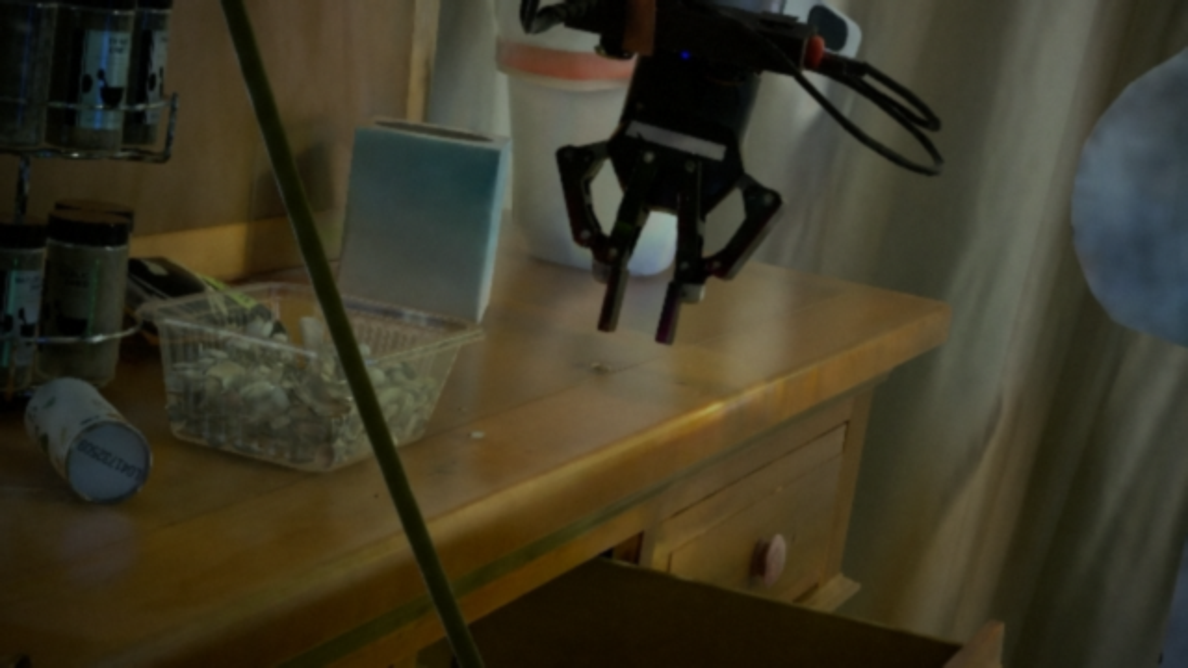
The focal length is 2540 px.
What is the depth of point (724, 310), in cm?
213.8
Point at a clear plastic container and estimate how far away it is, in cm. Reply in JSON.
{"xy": [195, 323], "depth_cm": 132.6}
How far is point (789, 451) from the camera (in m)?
2.152
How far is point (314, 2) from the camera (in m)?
1.925
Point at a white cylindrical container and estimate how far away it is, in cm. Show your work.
Location: (110, 457)
Opposite edges: (57, 471), (116, 412)
Apparent size = √((116 - 57)² + (471 - 412)²) = 83 px
Real size ≈ 3.9 cm
Distance from the camera = focal length · real size / apparent size = 2540 · 3.9 / 83 = 119.3 cm
